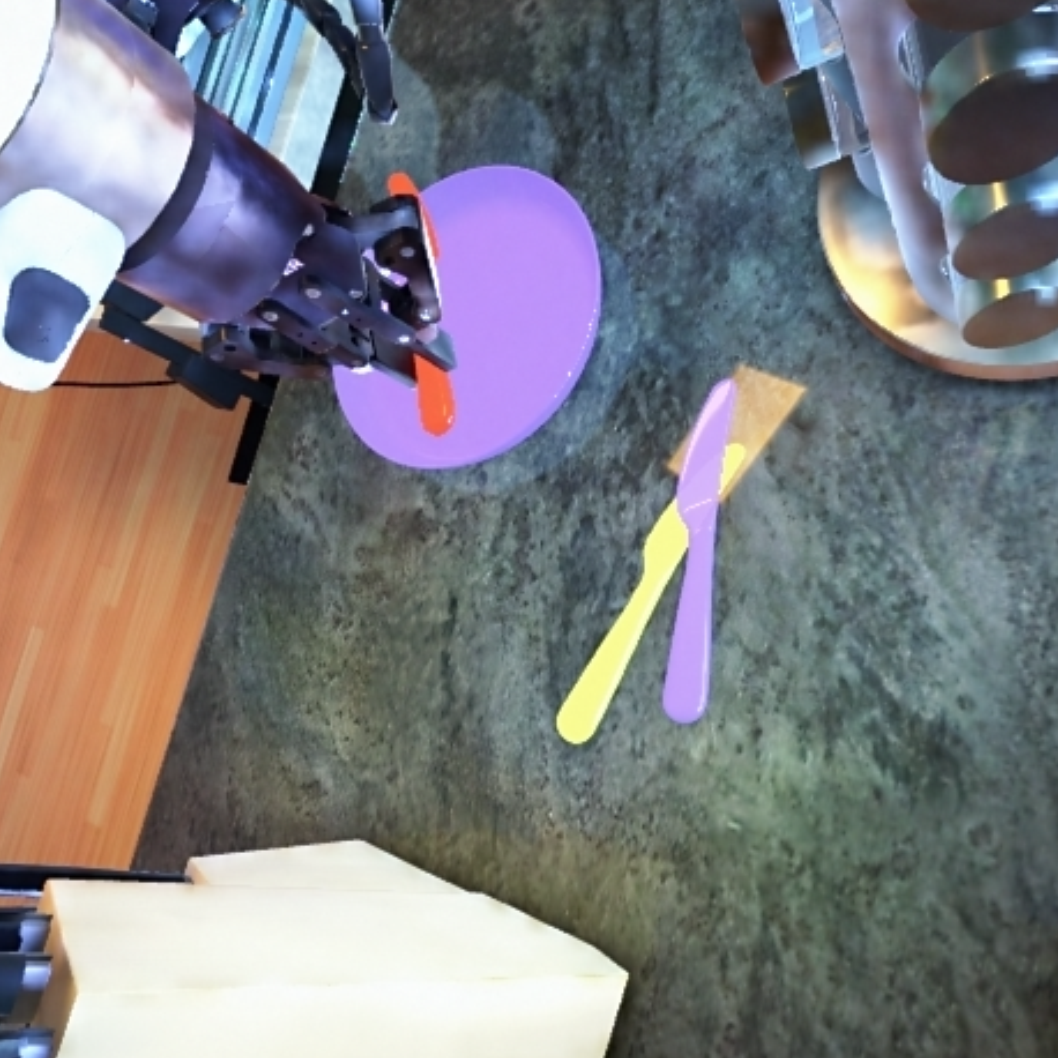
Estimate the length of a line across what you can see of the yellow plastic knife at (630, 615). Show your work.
True size ≈ 12.7 cm
Opposite edges: (568, 739), (680, 517)
Size in pixels = sqrt((680 - 568)^2 + (739 - 517)^2) = 249 px
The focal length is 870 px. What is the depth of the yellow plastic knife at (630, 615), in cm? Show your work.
Distance = focal length * true size / size in pixels = 870 * 12.7 / 249 = 44.4 cm
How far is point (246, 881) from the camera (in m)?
0.385
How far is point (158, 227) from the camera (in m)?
0.309
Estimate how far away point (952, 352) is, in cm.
38.4
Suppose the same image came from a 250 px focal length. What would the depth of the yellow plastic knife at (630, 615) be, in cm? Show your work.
Distance = focal length * true size / size in pixels = 250 * 12.7 / 249 = 12.8 cm
